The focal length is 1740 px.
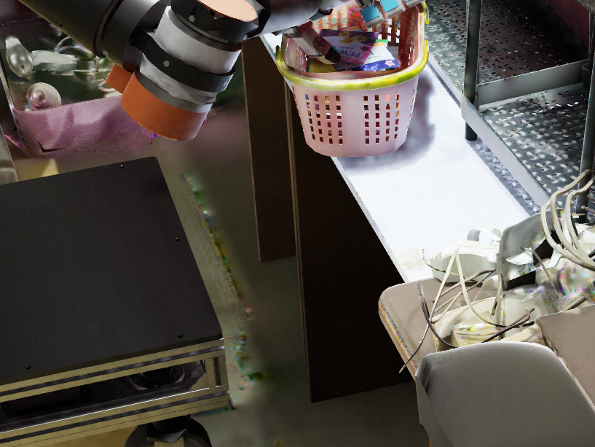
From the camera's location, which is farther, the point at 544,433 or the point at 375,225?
the point at 375,225

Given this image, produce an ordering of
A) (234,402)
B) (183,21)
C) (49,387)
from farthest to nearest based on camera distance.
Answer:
1. (234,402)
2. (49,387)
3. (183,21)

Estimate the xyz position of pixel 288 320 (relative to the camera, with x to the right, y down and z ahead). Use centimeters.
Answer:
(-1.7, 17.6, 315.5)

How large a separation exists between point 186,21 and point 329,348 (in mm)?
1239

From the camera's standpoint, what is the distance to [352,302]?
9.389 feet

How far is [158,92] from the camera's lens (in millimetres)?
1772

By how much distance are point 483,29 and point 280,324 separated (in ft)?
2.685

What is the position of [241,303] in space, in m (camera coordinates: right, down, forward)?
(-0.103, 0.148, 3.206)

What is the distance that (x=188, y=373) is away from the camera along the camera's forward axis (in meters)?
2.637

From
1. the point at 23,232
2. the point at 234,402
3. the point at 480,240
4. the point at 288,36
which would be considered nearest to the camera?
the point at 480,240

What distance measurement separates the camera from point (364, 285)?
2849mm

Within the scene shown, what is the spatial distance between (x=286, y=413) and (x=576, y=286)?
45.09 inches

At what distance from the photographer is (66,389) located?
2593 millimetres

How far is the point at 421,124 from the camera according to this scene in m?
2.340

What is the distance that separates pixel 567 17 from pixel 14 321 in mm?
925

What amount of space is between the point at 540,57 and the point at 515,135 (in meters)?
0.278

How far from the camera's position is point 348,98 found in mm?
2208

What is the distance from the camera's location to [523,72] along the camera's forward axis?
2.440 meters

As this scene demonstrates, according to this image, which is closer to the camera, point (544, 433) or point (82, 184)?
point (544, 433)

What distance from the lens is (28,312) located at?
2.581 meters

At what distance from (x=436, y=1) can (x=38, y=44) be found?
4.927 feet

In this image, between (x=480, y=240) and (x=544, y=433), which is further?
(x=480, y=240)

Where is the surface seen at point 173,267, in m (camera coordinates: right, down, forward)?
(-0.189, 0.068, 2.653)
